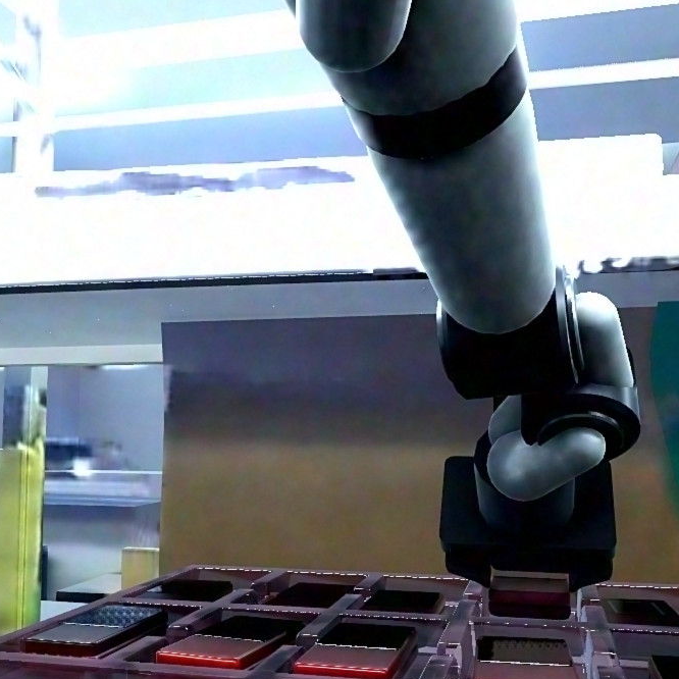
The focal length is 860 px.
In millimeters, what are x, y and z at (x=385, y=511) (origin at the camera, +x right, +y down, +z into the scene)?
(42, 158, 792)

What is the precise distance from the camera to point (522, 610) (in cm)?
57.1

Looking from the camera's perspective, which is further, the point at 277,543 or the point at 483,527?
the point at 277,543

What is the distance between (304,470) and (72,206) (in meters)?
0.374

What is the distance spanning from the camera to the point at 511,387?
413mm

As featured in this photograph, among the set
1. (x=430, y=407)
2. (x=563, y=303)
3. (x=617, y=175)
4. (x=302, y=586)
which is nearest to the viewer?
(x=563, y=303)

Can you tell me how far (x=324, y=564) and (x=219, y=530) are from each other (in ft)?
0.355

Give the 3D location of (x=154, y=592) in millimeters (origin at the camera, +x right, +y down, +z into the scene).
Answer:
(-143, 196, 658)

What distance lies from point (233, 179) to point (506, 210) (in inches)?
9.02

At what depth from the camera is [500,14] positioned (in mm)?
266

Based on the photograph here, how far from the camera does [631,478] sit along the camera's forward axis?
746mm

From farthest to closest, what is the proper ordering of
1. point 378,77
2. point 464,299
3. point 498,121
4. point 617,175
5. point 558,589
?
1. point 558,589
2. point 617,175
3. point 464,299
4. point 498,121
5. point 378,77

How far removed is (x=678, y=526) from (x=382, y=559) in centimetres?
25.5

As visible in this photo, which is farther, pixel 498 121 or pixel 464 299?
pixel 464 299

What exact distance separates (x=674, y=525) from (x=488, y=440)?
1.022 feet

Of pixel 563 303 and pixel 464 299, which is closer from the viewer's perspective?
pixel 464 299

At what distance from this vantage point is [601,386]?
42.5cm

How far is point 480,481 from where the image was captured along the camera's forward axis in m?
0.500

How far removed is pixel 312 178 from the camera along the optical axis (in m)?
0.502

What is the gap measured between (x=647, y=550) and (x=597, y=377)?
380 mm

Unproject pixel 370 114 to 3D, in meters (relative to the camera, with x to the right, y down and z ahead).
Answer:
(0.010, -0.074, 0.289)

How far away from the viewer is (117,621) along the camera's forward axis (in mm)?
550

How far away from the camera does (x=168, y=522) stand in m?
0.840
